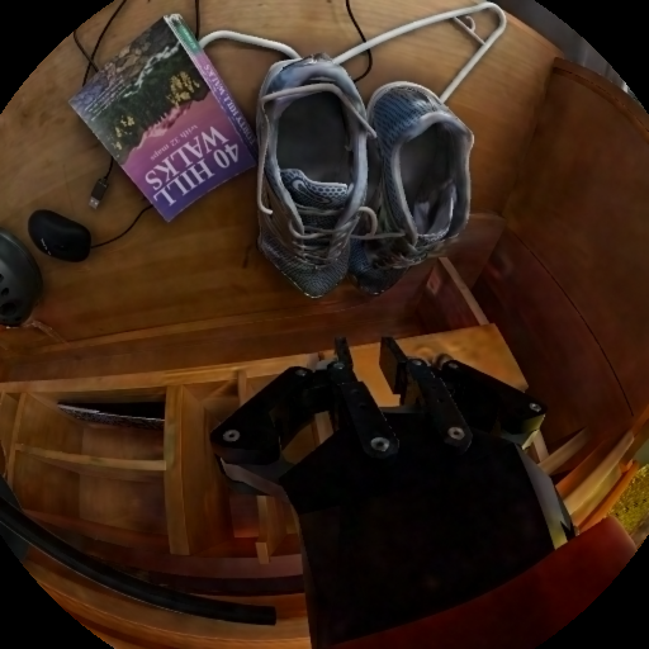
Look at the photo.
**Question:** Judging from the image, how far is the clothes hanger located at <460, 77> from the surface at <453, 498>? Don't use digits.
**Answer:** Thirty-three centimetres.

**Question:** How far is the grey sneaker located at <313, 192> to the purple paperback book located at <200, 132>? Don't use digits.
**Answer:** Twelve centimetres.

**Question:** How far back from the lens is the surface at <223, 131>? Don't use digits.
**Answer:** Seventeen centimetres.

**Question:** From the camera, how far is the grey sneaker located at <313, 192>? Don't use digits.
**Answer:** Sixteen centimetres.

**Question:** Less than 9 centimetres between the lens and the clothes hanger located at <460, 77>? Yes or no?
**Answer:** No.

**Question:** Depth to the black computer mouse located at <56, 233>, please. Don't use digits.
**Answer:** Eighteen centimetres.

